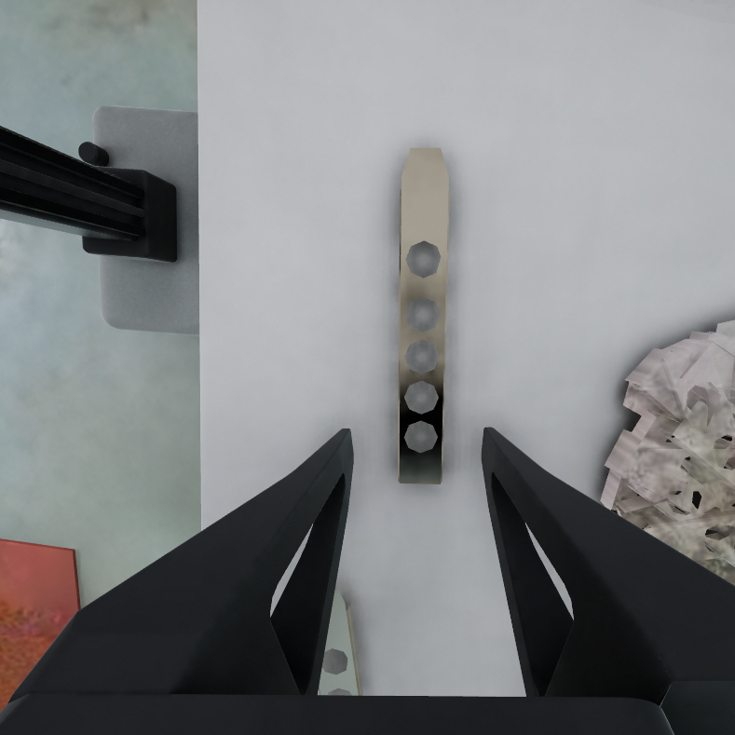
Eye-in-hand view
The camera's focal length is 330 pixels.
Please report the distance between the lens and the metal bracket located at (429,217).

Looks like 108 mm.

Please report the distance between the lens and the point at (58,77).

Looks like 918 mm.

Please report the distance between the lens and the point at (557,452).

Looks like 125 mm.

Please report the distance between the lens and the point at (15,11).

Looks like 904 mm.

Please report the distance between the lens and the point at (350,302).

Looks like 127 mm.

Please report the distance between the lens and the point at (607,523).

Looks like 55 mm.

